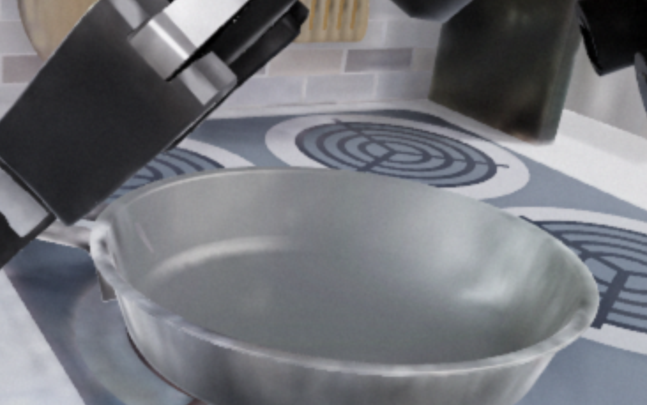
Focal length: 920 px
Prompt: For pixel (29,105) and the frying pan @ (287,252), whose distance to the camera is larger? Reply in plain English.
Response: Of pixel (29,105) and the frying pan @ (287,252), the more remote from the camera is the frying pan @ (287,252).

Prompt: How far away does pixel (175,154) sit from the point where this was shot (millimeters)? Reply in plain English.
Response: The estimated depth of pixel (175,154) from the camera is 380mm.

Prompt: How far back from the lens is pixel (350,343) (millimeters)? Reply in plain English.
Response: The distance from the camera to pixel (350,343) is 236mm.

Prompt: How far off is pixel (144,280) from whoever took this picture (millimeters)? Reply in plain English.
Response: The distance between the lens and pixel (144,280) is 249mm.

